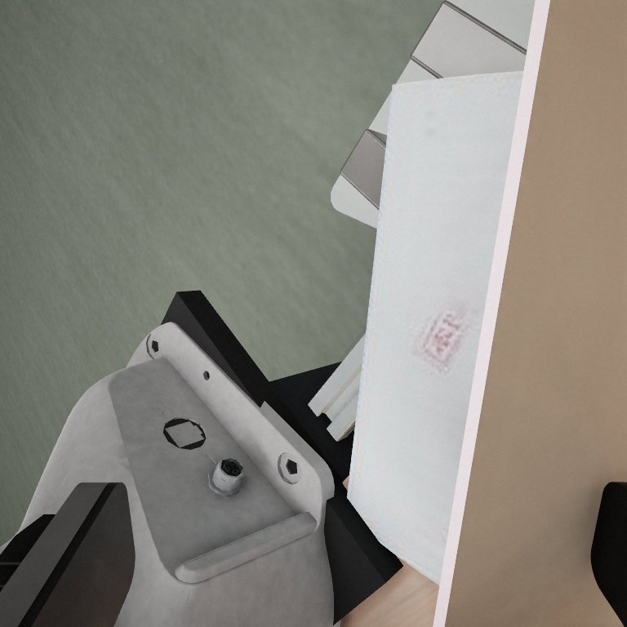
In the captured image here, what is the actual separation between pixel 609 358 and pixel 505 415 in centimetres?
2.5

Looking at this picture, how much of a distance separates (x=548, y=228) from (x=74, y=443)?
25.8 cm

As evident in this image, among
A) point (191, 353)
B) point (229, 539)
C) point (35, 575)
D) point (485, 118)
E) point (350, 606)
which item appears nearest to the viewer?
point (35, 575)

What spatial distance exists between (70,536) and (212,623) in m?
0.169

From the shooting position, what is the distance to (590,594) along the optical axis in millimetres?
99

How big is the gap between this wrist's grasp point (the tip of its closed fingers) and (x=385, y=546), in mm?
174

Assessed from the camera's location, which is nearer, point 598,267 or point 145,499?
point 598,267

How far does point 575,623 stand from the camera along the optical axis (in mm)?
97

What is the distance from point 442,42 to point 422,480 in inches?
8.31

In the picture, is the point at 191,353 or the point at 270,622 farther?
the point at 191,353

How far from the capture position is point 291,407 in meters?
0.317

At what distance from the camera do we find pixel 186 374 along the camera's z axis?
315 millimetres

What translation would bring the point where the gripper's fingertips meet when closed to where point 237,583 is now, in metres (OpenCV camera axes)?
(-0.043, 0.081, 0.122)

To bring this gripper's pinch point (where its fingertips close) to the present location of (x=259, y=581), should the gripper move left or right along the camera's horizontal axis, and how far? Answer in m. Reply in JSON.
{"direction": "left", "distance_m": 0.034}

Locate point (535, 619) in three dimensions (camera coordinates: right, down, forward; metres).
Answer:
(0.039, 0.054, 0.089)

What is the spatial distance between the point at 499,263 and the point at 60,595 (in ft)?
0.236

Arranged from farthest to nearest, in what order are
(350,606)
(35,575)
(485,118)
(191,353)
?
1. (191,353)
2. (350,606)
3. (485,118)
4. (35,575)

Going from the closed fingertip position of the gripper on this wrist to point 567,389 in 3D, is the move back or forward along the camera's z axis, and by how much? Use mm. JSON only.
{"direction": "back", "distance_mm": 19}

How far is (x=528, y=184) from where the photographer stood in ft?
0.208

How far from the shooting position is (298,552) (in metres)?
0.245

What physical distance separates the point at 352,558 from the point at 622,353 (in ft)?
0.660

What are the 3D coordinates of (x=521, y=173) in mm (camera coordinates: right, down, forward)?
(26, -17, 62)

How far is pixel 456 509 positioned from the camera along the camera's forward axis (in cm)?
7.2

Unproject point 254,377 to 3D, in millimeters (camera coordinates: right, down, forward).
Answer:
(-35, 38, 297)

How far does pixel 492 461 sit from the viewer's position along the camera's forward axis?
0.237ft

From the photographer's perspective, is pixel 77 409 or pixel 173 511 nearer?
pixel 173 511

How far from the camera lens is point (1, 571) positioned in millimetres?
73
